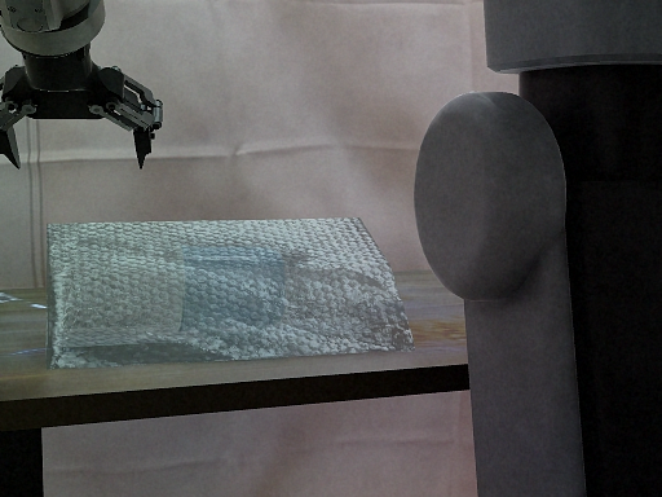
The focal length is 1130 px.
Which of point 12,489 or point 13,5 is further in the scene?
point 12,489

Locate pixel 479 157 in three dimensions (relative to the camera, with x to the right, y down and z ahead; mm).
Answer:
(95, -58, 720)

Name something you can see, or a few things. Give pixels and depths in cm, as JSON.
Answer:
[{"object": "silver-grey bubble wrap sheet", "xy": [217, 273], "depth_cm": 99.9}]

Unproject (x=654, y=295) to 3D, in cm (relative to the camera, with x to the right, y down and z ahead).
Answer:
(21.0, 3.1, 73.0)

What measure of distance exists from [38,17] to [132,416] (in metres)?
0.295

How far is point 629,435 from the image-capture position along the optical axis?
0.714m

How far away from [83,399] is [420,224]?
0.275m

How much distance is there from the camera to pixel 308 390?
0.879m

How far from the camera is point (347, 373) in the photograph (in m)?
0.890

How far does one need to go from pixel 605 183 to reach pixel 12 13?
39.9 centimetres

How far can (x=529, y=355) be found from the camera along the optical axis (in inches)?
28.85

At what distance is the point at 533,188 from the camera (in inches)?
27.76

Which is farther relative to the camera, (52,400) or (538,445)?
(52,400)

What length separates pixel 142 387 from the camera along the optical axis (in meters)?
0.840

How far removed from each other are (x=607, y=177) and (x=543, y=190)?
0.056m

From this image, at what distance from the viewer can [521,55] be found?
0.761m

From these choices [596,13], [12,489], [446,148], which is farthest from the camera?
[12,489]

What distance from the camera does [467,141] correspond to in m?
0.734
